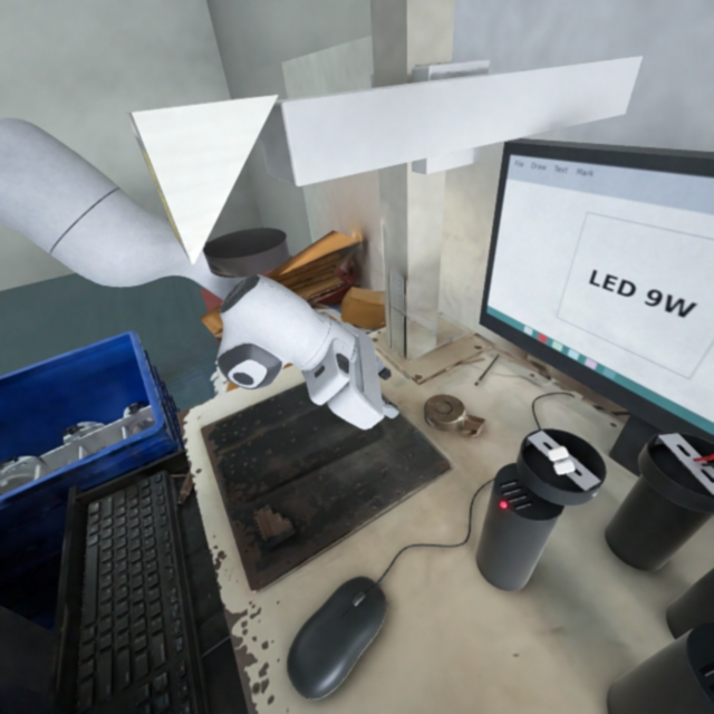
* **the black mouse at x=324, y=671-the black keyboard at x=134, y=594 closer to camera:** black mouse
* **closer to camera (the surface at x=623, y=316 vs the round brown disc at x=450, y=406):** surface at x=623, y=316
* **the dark cylinder at x=665, y=469 camera range (inches):** 12.5
* **the surface at x=513, y=242 to the surface at x=675, y=629 depth separation (inches):** 5.9
* **depth diff the surface at x=296, y=260 - the surface at x=93, y=588 (inches):** 53.9
* **Euclidean the black keyboard at x=134, y=594–the black mouse at x=324, y=671 (inches):** 12.3
